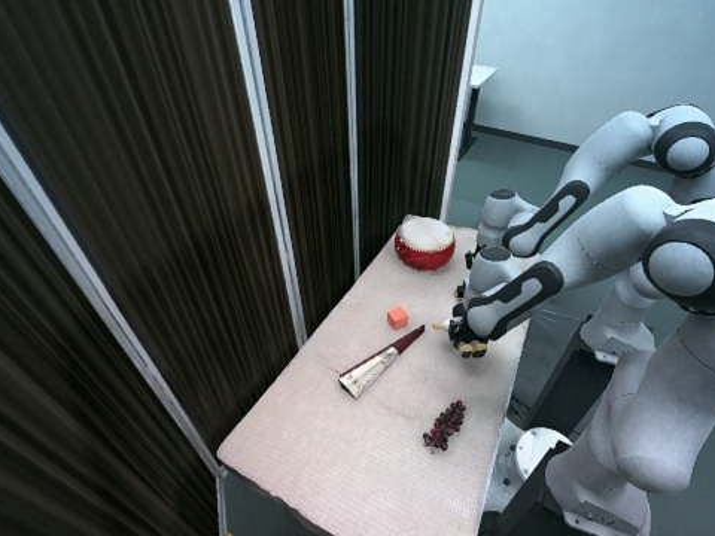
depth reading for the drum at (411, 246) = 52.5 inches.
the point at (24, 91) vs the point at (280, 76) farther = The point at (280, 76).
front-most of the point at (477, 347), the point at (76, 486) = The point at (76, 486).
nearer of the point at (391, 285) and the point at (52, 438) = The point at (52, 438).
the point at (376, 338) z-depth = 46.0 inches.
